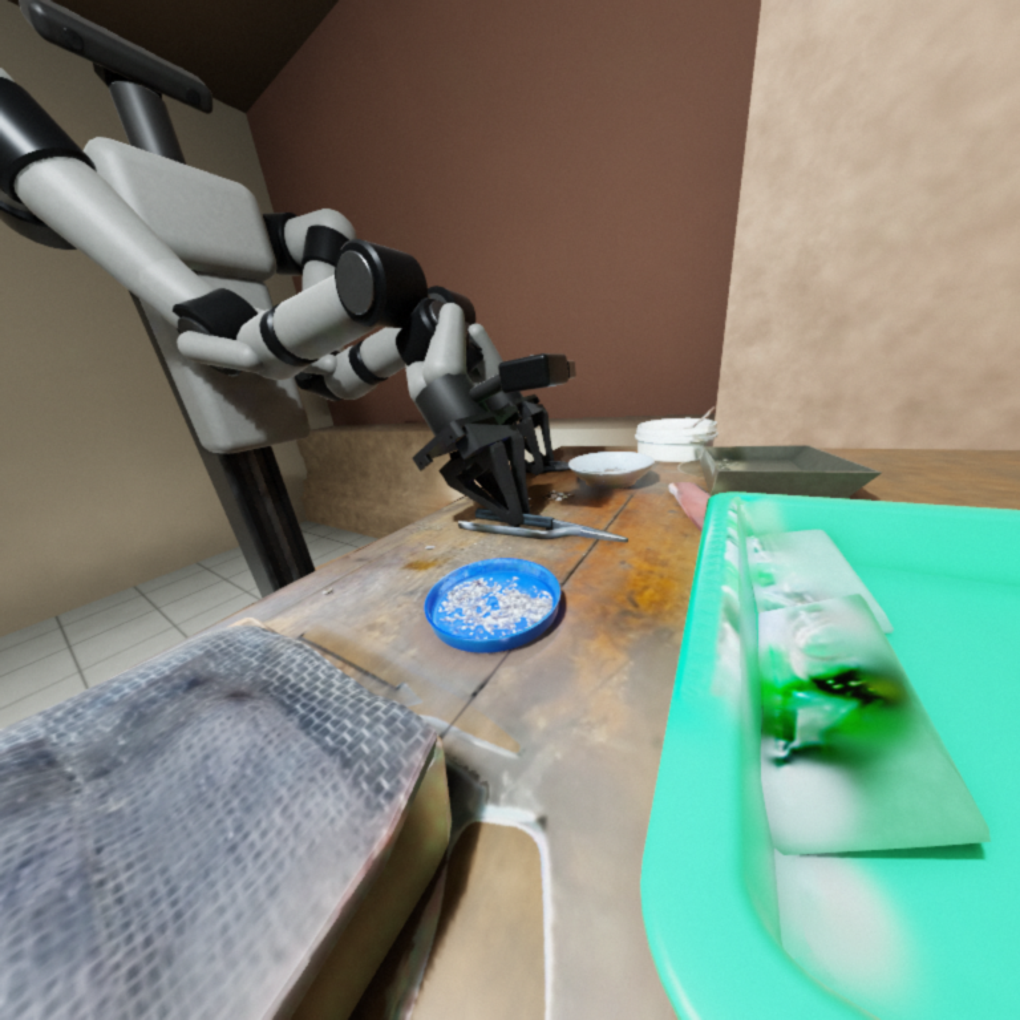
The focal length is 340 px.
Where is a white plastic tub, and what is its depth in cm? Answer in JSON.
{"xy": [658, 440], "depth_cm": 47.2}
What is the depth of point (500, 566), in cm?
24.9
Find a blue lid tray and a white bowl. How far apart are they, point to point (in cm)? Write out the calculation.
Blue lid tray: pixel (523, 583), depth: about 23.2 cm
White bowl: pixel (593, 478), depth: about 38.9 cm
Gap in the image plane: about 12.1 cm
Depth gap = 38.9 - 23.2 = 15.7 cm
Straight-line distance = sqrt(gap in the image plane^2 + depth gap^2) = sqrt(12.1^2 + 15.7^2) = 19.8 cm
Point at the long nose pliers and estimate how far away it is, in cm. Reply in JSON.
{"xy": [529, 519], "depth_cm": 31.7}
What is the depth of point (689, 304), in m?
1.400
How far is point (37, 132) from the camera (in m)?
0.336
